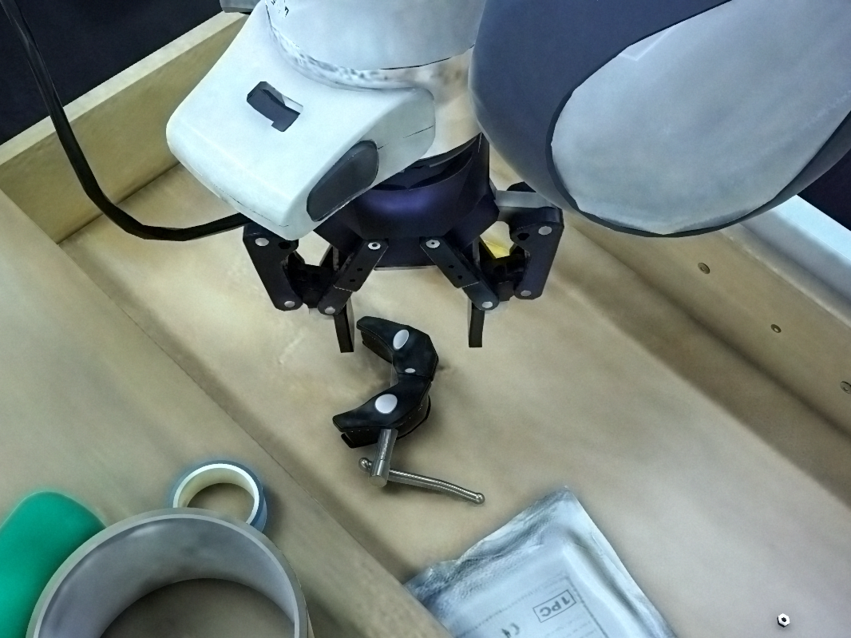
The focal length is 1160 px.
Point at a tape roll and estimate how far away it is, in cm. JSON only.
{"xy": [62, 607], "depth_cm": 36.8}
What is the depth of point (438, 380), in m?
0.641
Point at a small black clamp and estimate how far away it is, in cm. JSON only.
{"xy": [402, 352], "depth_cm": 62.5}
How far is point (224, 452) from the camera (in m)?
0.446
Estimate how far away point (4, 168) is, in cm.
62.4
